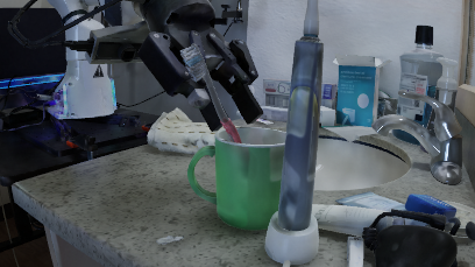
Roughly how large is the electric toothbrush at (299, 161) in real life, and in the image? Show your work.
True size ≈ 15.2 cm
Edges: (293, 230), (311, 37)
Apparent size = √((311 - 293)² + (230 - 37)²) = 194 px
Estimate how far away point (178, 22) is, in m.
0.33
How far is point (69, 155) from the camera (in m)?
0.62
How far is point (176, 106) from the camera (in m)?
1.56
